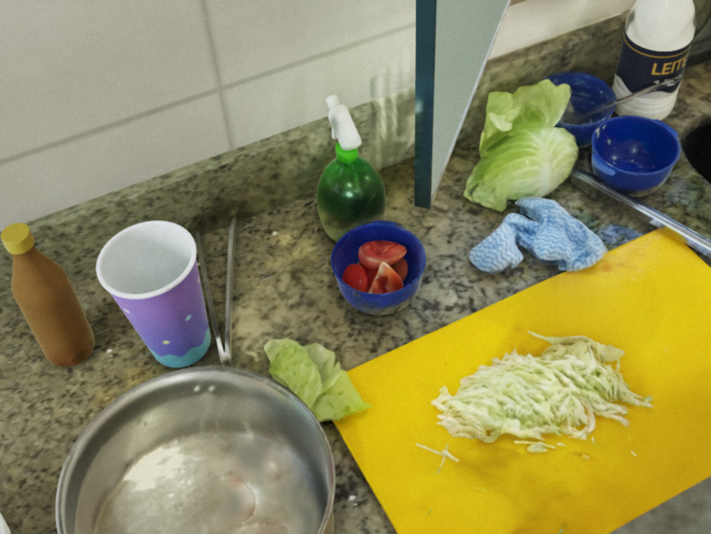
For the green cabbage leaves at <537, 148> and the brown sauce bottle at <53, 324>, whose distance to the camera is larger?
Answer:
the green cabbage leaves
Quick one: depth of the green spray bottle at <343, 209>, in cm? Round it.
Answer:
approx. 110 centimetres
Is the spot at pixel <678, 234> nearer the camera than the spot at pixel <416, 516>, or is it the reverse?
Answer:
the spot at pixel <416, 516>
Estimate depth: the purple cup at <154, 264>. Answer in cm. Round it.
Answer:
approx. 102 centimetres
how about the spot at pixel <680, 430>, is it farther than 200 centimetres from the camera
(Y/N)
Answer:
N
So how far is the green spray bottle at <343, 209> from the purple cup at <154, 264>, in cm? Round it.
Answer:
approx. 23 centimetres
